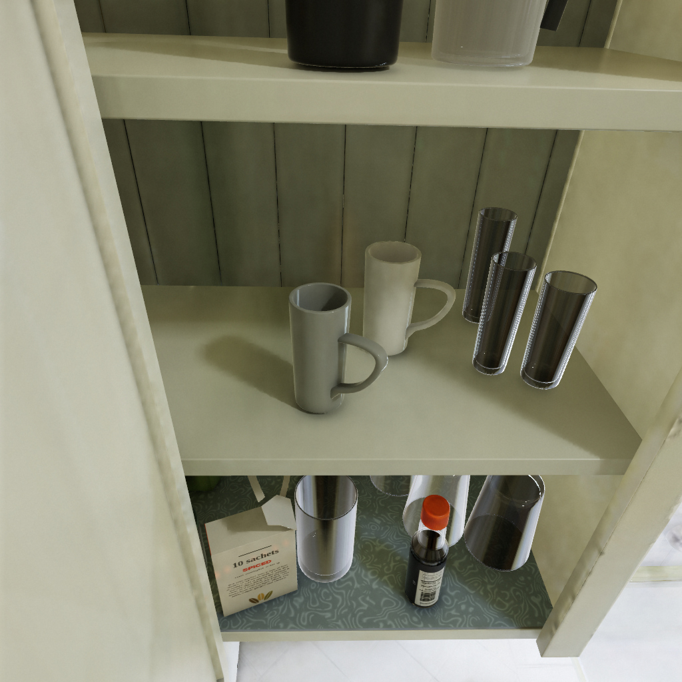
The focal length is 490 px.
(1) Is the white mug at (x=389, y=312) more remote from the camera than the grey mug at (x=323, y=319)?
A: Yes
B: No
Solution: A
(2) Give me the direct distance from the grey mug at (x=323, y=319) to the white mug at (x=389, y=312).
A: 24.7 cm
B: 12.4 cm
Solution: B
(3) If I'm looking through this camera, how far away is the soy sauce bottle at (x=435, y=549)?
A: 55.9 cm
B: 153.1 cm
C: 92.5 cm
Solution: A
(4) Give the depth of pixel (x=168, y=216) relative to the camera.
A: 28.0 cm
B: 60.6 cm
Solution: B
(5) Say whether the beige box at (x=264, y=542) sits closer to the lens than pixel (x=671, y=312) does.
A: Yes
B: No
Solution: B
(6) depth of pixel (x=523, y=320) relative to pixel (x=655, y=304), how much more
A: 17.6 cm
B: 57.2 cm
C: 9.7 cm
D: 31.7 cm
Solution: A
